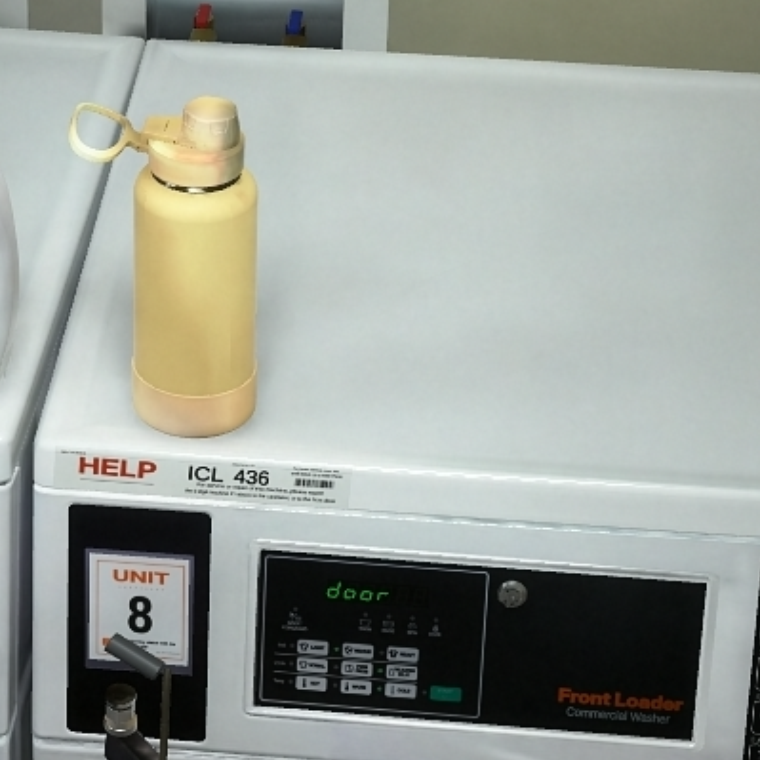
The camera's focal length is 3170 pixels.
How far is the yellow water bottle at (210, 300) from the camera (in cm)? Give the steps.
True size: about 9.1 cm
Edge pixels: (133, 300), (257, 300)
Apparent size = 257 - 133 = 124 px
Depth = focal length * true size / apparent size = 3170 * 9.1 / 124 = 232.6 cm
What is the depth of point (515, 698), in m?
2.393
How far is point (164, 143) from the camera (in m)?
2.279
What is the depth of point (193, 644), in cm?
240.5
